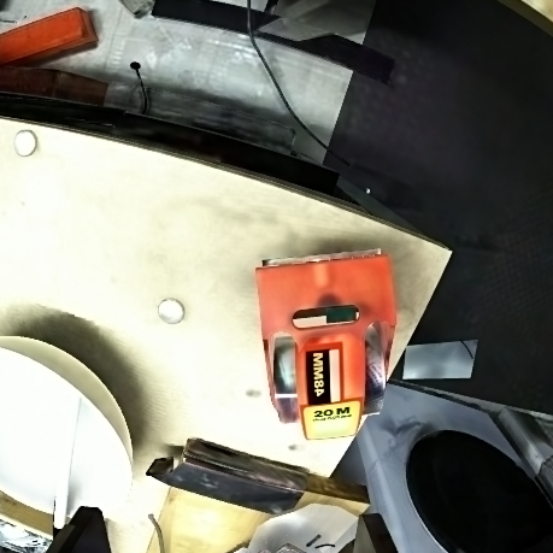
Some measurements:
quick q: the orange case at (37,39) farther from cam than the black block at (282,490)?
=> Yep.
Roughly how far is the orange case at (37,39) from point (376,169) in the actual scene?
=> 1.035 m.
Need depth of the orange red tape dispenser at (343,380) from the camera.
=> 0.162 m.
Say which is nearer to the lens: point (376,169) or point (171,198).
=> Point (171,198).
